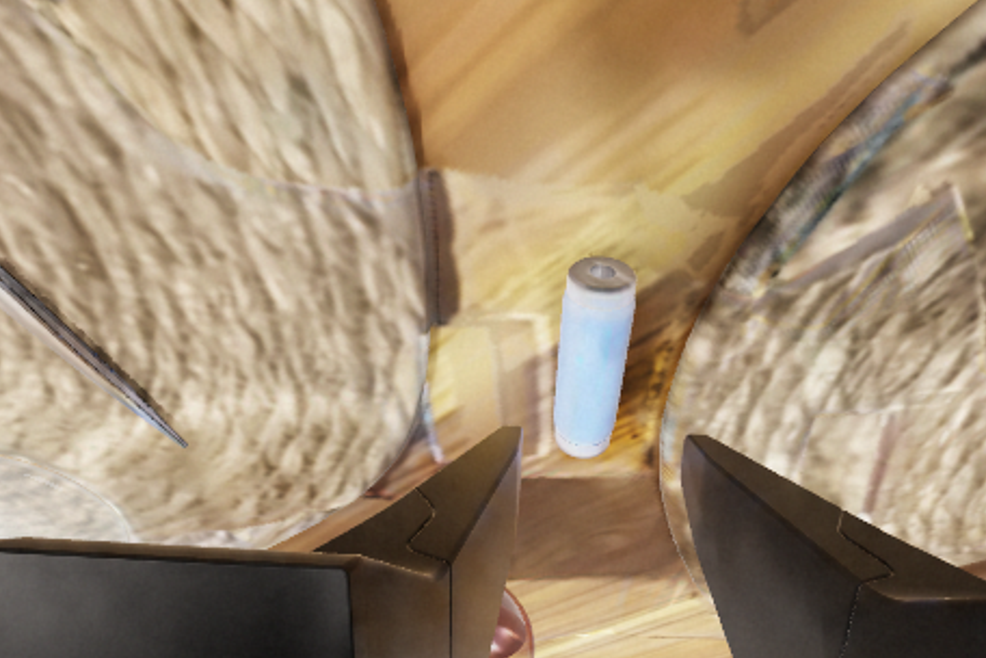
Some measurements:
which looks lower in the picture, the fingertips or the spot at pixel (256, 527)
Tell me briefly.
The spot at pixel (256, 527) is lower in the picture.
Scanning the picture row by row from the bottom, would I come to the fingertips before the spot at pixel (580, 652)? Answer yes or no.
No.
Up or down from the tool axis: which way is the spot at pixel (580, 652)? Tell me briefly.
Move the gripper down.
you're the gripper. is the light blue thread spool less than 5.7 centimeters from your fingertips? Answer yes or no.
yes
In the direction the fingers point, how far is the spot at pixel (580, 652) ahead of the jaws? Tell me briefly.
About 10.4 centimeters, forward only.
